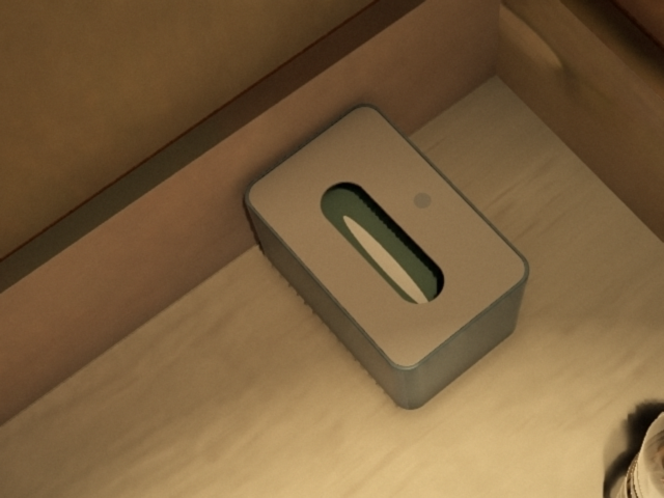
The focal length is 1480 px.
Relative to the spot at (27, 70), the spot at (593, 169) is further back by 27.6 centimetres.
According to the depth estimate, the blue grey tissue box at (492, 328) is 91.0 centimetres from the camera.
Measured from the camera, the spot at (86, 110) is 78.8 centimetres away.
